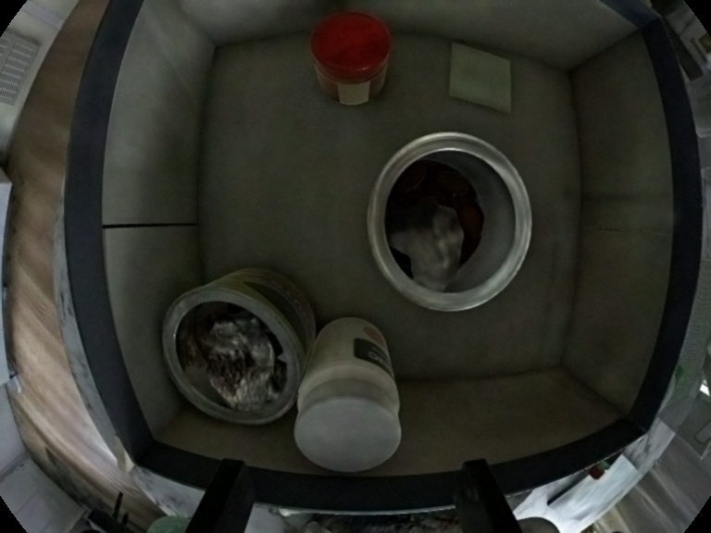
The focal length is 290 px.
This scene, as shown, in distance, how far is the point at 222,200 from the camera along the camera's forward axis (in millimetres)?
187

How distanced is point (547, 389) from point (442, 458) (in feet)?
0.370

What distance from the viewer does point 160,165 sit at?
137 mm

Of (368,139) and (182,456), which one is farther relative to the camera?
(368,139)

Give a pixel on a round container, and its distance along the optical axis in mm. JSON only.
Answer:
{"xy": [233, 373], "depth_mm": 158}

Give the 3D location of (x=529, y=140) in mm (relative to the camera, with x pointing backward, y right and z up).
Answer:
(-180, 132, 96)

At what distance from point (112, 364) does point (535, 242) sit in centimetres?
27.7

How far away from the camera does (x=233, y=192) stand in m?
0.186

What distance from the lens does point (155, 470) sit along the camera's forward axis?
9.6cm

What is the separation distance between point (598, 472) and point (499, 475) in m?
0.295

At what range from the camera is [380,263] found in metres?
0.130

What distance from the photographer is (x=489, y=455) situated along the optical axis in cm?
12.5

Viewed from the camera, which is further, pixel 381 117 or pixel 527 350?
pixel 527 350

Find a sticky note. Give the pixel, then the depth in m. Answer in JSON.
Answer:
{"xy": [493, 91], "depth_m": 0.172}

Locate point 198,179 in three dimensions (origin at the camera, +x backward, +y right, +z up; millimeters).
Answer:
(-183, -113, 63)

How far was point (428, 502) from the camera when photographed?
101mm

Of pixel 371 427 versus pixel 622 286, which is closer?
pixel 371 427

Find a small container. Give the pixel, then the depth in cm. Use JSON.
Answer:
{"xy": [358, 96], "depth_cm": 16.3}

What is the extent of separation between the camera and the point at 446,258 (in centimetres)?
15.9

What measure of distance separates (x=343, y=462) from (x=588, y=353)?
0.204m
